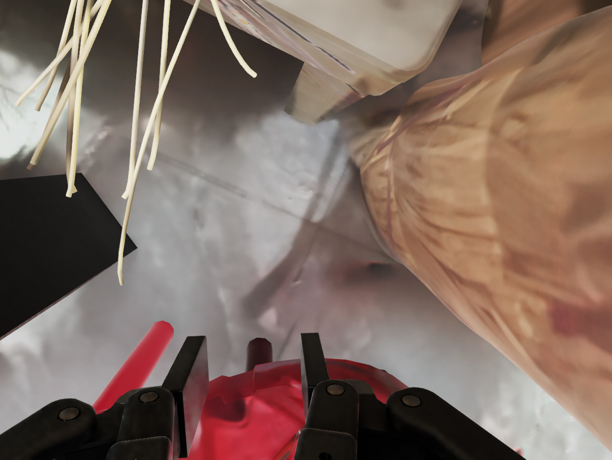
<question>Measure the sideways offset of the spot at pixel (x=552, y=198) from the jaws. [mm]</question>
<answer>right: 132 millimeters</answer>
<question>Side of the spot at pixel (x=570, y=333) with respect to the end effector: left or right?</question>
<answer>right</answer>
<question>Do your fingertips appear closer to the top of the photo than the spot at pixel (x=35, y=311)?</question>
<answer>no</answer>
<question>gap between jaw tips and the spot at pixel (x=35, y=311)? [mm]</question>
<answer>285 millimeters</answer>
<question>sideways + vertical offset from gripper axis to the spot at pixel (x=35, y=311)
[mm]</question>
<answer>left: 198 millimeters; down: 57 millimeters</answer>
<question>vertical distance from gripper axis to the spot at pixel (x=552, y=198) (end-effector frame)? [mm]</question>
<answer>up: 55 millimeters</answer>
